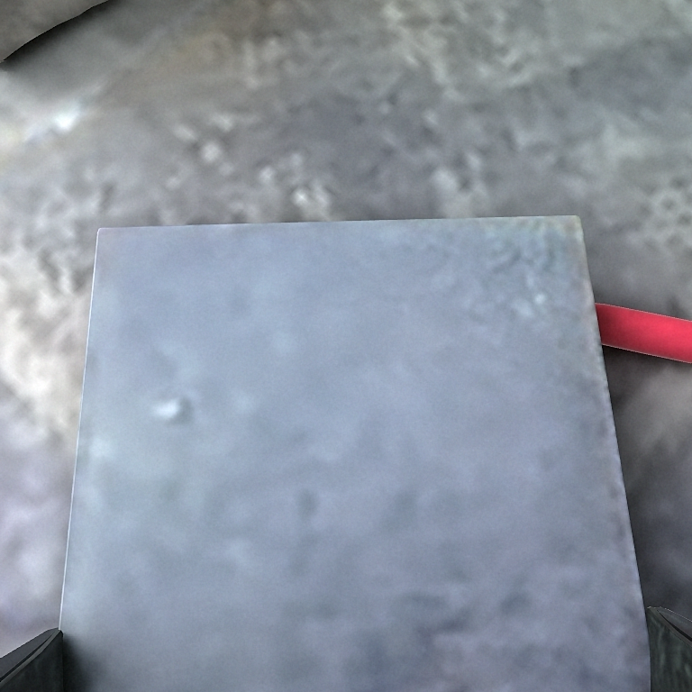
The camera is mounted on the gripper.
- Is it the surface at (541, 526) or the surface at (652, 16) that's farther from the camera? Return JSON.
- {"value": "surface at (652, 16)"}
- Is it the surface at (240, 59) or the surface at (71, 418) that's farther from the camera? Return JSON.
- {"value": "surface at (240, 59)"}
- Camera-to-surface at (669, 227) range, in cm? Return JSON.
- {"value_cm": 13.6}
